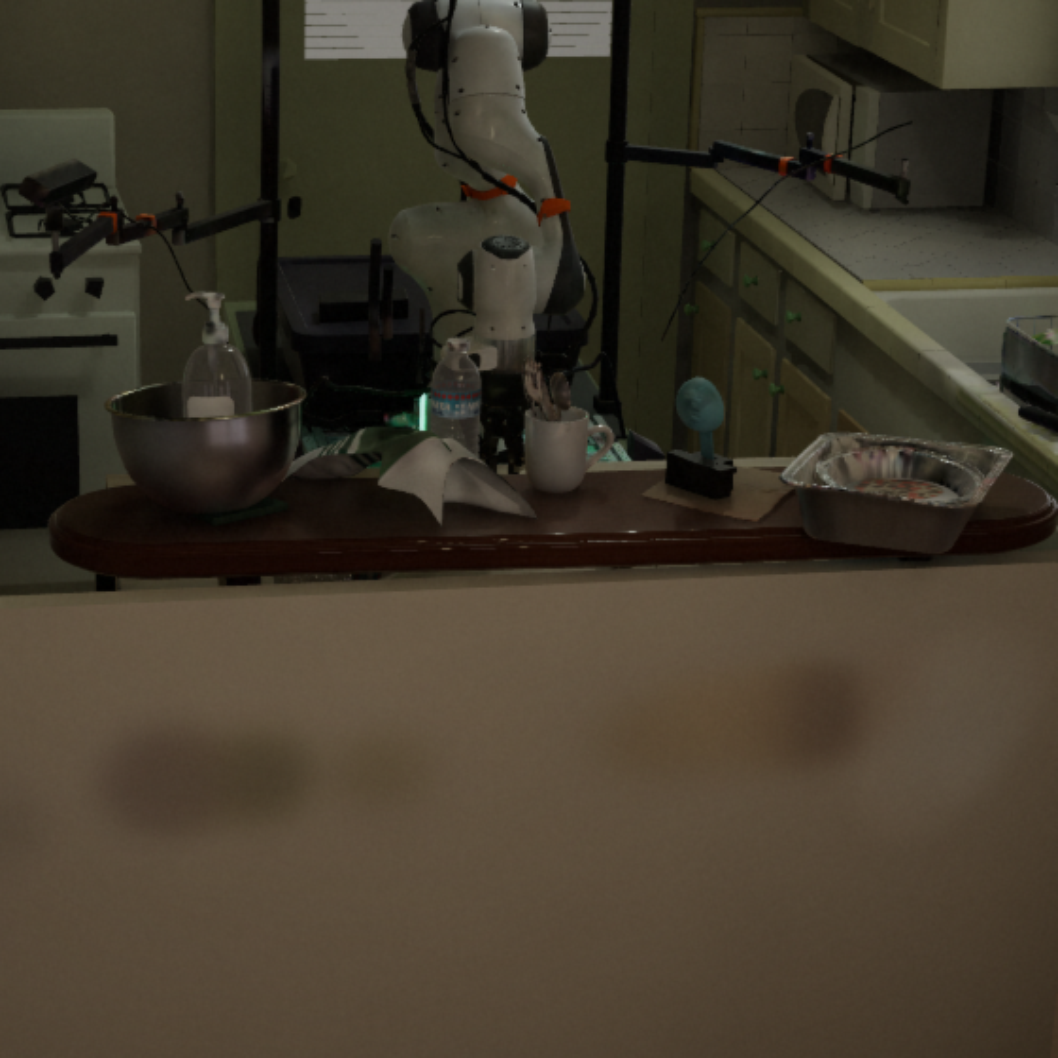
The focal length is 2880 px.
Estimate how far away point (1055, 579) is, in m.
3.718
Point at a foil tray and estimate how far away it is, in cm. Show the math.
Pixel: (913, 526)
Edges: (782, 482), (981, 501)
Size in pixels = √((981 − 782)² + (501 − 482)²) = 200 px
True size ≈ 24.3 cm
Depth = focal length × true size ÷ size in pixels = 2880 × 24.3 ÷ 200 = 349.9 cm
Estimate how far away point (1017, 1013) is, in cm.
393.8
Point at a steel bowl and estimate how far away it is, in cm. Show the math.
Pixel: (167, 446)
Edges: (117, 451), (298, 442)
Size in pixels = √((298 − 117)² + (451 − 442)²) = 181 px
True size ≈ 22.7 cm
Depth = focal length × true size ÷ size in pixels = 2880 × 22.7 ÷ 181 = 361.2 cm
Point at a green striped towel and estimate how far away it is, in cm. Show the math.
Pixel: (461, 471)
Edges: (321, 447), (526, 503)
Size in pixels = √((526 − 321)² + (503 − 447)²) = 213 px
True size ≈ 27.3 cm
Depth = focal length × true size ÷ size in pixels = 2880 × 27.3 ÷ 213 = 369.1 cm
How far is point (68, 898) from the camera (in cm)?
361.0
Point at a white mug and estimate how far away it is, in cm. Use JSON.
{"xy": [560, 461], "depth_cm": 372.7}
